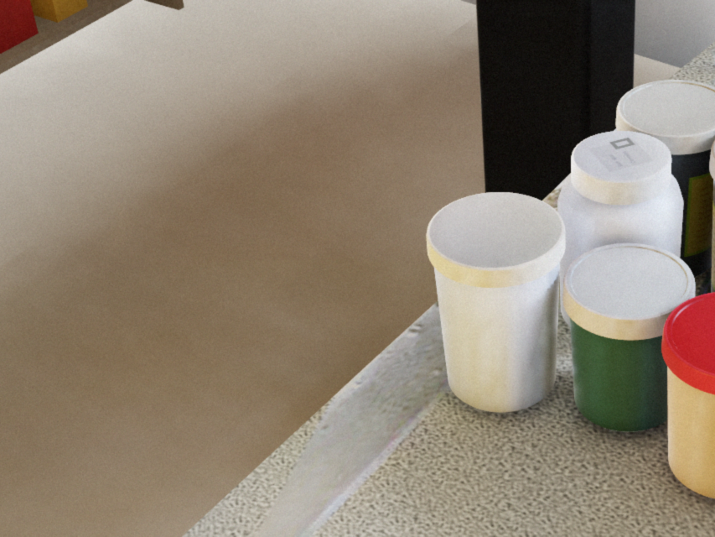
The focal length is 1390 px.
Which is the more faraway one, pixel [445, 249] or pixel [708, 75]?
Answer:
Pixel [708, 75]
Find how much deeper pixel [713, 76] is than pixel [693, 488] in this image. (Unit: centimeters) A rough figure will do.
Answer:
43 centimeters
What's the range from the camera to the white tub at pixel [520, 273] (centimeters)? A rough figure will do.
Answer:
89 centimeters
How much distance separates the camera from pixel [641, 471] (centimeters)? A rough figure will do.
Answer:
91 centimeters
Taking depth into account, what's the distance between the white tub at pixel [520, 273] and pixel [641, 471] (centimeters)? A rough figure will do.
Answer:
15 centimeters
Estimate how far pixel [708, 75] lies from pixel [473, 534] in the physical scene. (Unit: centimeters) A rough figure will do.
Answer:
62 centimeters
